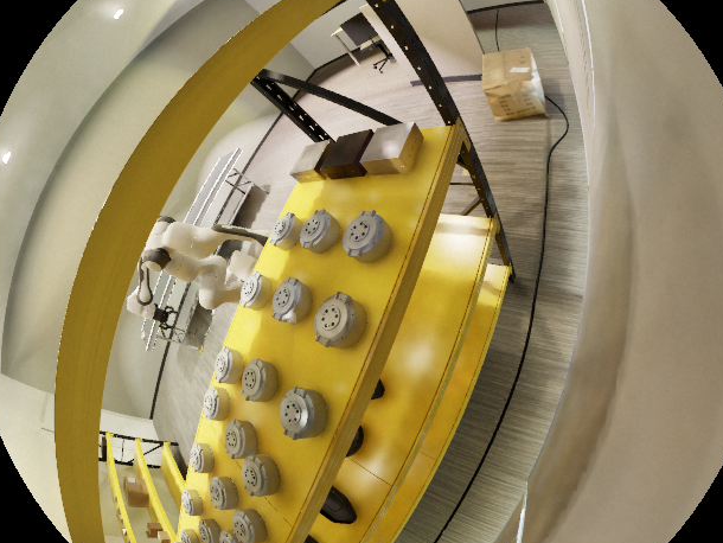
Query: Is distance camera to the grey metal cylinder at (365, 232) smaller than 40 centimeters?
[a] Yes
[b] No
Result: b
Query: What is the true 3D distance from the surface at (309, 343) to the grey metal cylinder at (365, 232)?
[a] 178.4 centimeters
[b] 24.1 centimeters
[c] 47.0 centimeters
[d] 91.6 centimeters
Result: b
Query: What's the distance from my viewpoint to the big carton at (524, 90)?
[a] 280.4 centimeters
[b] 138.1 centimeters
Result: b
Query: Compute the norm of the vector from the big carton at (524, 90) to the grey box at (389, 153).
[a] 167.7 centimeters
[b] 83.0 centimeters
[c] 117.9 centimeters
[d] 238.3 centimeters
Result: a
